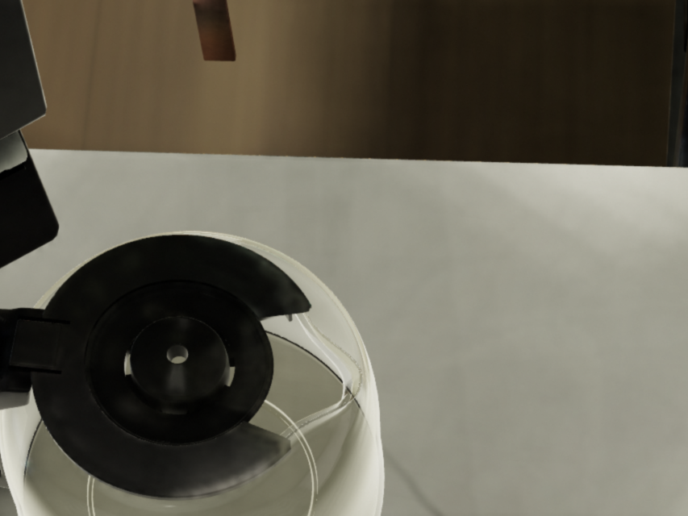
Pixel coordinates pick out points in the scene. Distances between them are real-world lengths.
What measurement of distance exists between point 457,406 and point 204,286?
12.9 cm

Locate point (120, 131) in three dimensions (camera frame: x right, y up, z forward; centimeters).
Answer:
(-16.4, 9.3, 217.2)

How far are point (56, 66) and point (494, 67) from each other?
0.325 meters

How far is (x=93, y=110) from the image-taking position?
218.2cm

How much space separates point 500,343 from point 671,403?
0.064m

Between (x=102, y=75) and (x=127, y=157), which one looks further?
(x=102, y=75)

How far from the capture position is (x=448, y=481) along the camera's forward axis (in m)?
1.023

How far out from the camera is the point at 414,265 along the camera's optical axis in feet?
3.494

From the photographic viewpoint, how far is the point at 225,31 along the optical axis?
5.333 feet

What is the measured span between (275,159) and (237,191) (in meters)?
0.019

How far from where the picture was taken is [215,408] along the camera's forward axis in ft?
3.054

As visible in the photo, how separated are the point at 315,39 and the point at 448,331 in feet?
3.837

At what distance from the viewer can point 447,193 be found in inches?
42.48

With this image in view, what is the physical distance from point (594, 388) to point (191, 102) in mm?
1172

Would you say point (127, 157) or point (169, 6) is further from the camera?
point (169, 6)

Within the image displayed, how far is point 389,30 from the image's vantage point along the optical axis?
220.6cm

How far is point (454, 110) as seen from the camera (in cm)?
217.0

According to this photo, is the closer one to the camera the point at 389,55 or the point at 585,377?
the point at 585,377

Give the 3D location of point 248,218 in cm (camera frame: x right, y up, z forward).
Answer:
(-3.5, 1.5, 107.7)

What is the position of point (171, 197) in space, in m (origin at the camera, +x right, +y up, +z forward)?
(-0.063, 0.022, 1.082)

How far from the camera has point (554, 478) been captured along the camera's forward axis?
1022 mm
